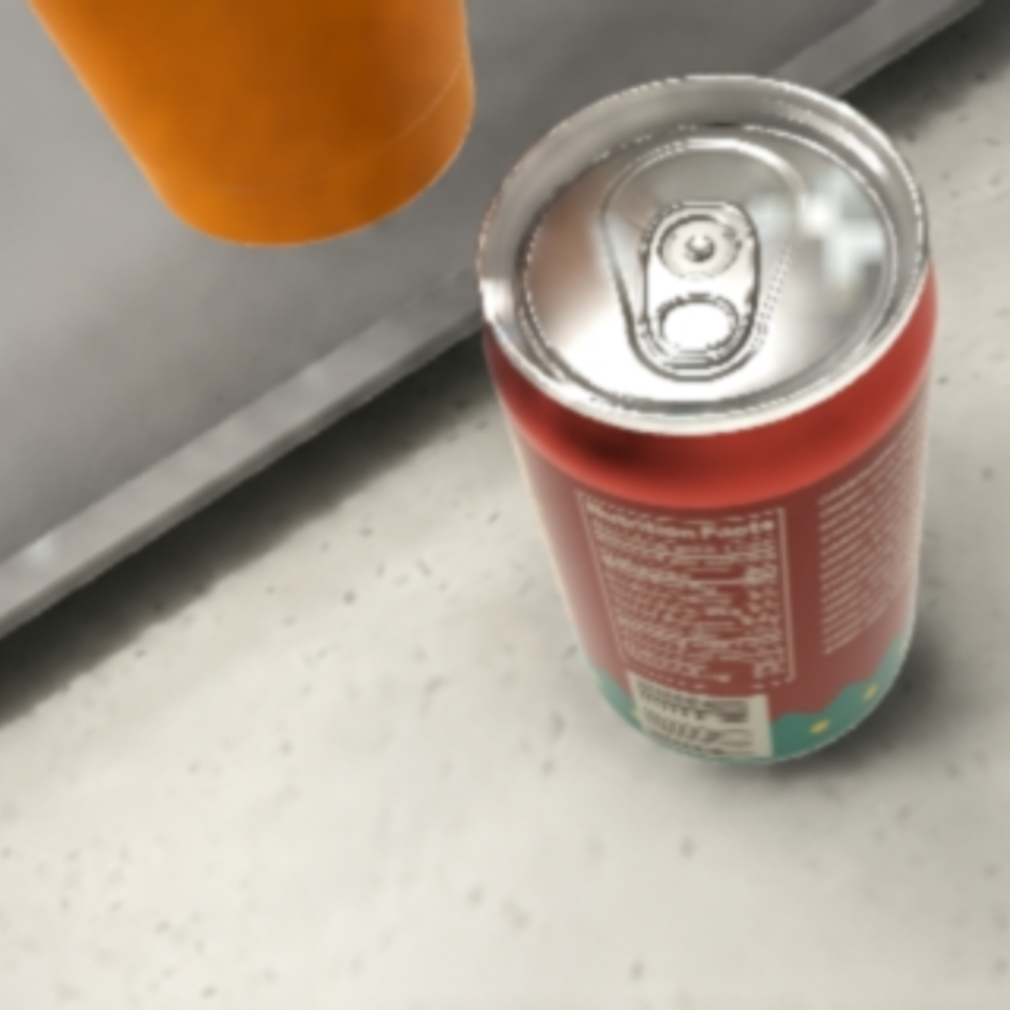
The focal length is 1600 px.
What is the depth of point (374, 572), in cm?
29.8
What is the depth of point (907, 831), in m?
0.257
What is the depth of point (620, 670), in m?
0.243
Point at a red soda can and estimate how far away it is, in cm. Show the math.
Pixel: (714, 222)
Edge pixels: (505, 418), (930, 418)
Span in pixels = 930 − 505 = 425 px
Real span ≈ 5.3 cm
Distance = focal length × real span ÷ span in pixels = 1600 × 5.3 ÷ 425 = 20.0 cm
